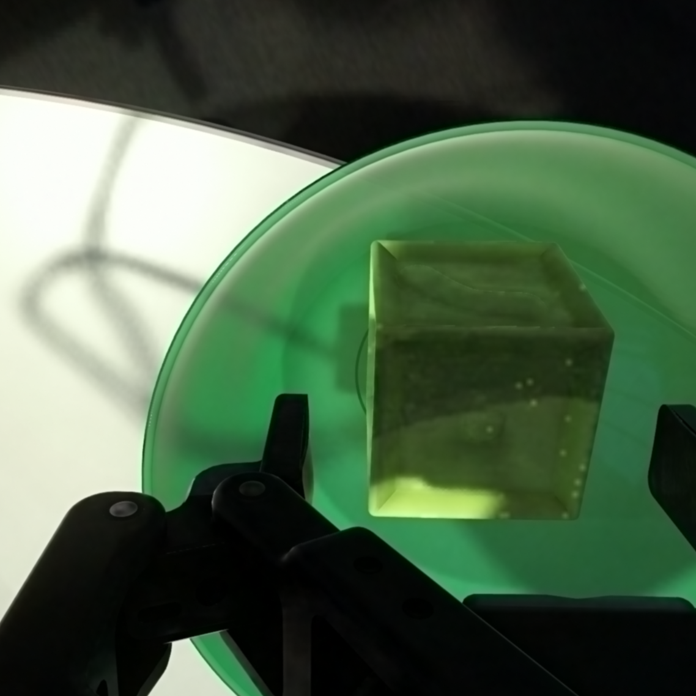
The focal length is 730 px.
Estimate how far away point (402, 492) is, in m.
0.184
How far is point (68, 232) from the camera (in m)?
0.221
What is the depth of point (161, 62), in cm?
91.1
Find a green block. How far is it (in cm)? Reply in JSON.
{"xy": [522, 397], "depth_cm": 17.2}
